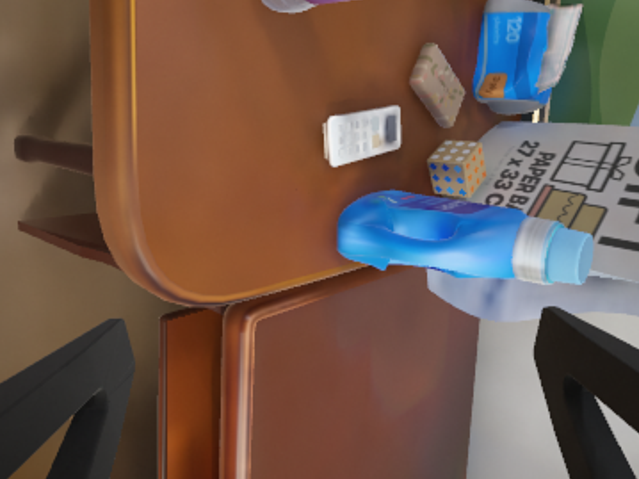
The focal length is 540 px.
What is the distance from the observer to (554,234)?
1.602 feet

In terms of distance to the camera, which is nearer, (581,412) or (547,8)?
(581,412)

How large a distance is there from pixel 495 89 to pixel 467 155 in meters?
0.136

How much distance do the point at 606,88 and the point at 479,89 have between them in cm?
23.0

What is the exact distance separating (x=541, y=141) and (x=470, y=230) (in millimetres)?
328

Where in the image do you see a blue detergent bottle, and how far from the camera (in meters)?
(378,228), 0.541 meters

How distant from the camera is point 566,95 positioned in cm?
84.1

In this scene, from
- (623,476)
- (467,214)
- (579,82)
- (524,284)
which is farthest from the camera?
(579,82)

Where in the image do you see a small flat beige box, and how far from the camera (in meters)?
[435, 89], 0.639 meters

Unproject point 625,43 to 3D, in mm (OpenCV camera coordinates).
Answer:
(464, -297, 781)

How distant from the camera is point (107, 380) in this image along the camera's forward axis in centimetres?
10.7

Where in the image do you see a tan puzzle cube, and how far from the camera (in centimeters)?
[452,168], 66.9 centimeters

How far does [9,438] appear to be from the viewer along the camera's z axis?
77 mm

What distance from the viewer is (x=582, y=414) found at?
103 mm

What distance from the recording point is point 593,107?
82.2 cm

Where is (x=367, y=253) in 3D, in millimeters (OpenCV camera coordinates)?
(51, 14, 552)

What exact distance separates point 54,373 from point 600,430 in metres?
0.098

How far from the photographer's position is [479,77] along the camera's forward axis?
74.8 centimetres

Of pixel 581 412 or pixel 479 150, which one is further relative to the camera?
pixel 479 150

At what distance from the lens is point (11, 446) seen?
7.8 centimetres
